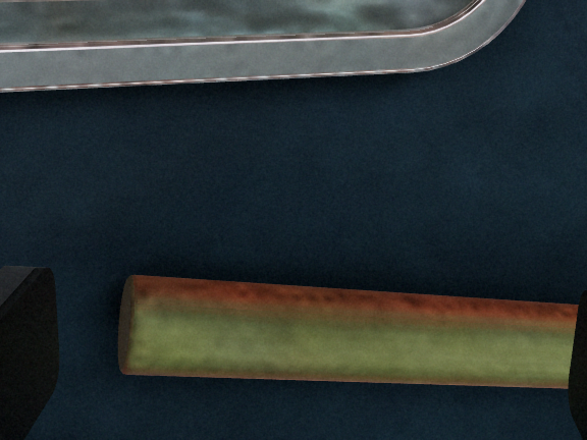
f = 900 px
> Measure how far the spot at (286,218) and the long rod at (444,340) are from each other. [cm]
5.6cm
> Measure how far the spot at (282,4) and the spot at (24,6) are from each other. [cm]
6.4cm
> Measure how far the spot at (372,217) and the spot at (389,193) are from each other. [cm]
0.9cm
> Measure how far the spot at (327,44) and the spot at (439,42) are from each other. [cm]
3.1cm
> I want to know how far the long rod at (444,340) is from the camera. [cm]
25.2cm
> depth from camera for the spot at (282,4)
[cm]
23.5cm
